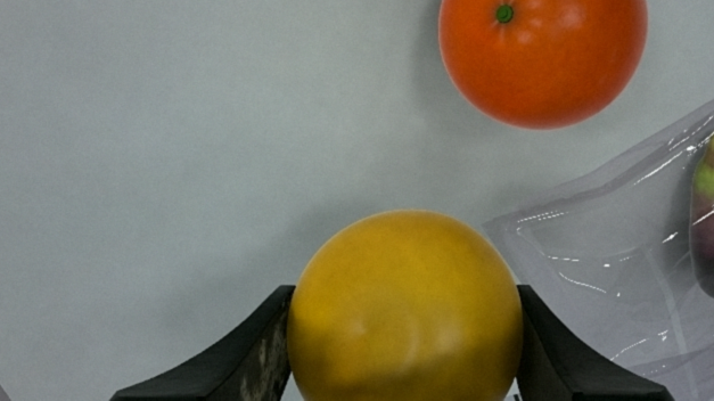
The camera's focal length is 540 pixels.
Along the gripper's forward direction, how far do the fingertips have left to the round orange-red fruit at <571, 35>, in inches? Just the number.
0.7
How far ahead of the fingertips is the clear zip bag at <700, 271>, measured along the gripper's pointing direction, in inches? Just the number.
3.4
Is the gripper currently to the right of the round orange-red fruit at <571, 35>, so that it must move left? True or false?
false
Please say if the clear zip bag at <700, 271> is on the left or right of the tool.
right
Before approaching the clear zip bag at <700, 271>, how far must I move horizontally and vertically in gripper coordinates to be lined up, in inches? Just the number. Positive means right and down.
[5.8, 1.5]
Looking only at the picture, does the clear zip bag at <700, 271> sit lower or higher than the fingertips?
higher
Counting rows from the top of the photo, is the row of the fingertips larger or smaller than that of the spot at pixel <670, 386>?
smaller
